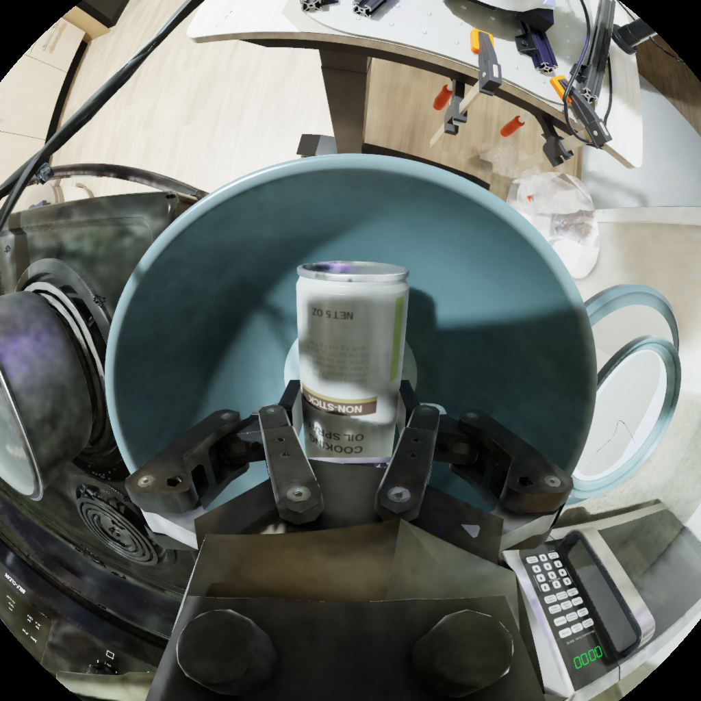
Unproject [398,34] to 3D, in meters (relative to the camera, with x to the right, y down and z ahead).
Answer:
(0.056, -0.365, 0.212)

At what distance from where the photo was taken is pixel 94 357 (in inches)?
7.97

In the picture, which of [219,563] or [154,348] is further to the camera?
[154,348]

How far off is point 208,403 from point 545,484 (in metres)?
0.23

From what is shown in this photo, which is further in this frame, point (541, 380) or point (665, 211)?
point (665, 211)

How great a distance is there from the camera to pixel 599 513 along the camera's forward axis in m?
0.35

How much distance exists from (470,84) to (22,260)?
1.959 ft

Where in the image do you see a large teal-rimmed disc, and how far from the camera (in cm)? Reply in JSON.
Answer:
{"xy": [617, 413], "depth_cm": 25.3}

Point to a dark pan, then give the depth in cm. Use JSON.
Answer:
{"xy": [54, 396], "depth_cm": 15.9}

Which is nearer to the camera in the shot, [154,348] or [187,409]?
[154,348]

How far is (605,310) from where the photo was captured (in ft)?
0.73

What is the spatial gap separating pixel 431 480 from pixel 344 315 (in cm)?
20.1

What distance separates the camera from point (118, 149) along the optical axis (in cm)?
87.2

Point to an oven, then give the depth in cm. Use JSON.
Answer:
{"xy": [133, 176], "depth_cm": 21.8}

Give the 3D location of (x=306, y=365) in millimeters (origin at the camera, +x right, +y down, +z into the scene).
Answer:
(-20, 7, 138)

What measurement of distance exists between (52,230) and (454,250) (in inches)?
13.67

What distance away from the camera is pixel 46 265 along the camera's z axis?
0.18 meters

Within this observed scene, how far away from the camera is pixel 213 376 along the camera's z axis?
0.22 m

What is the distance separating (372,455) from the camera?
15.1 centimetres

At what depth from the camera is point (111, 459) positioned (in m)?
0.24
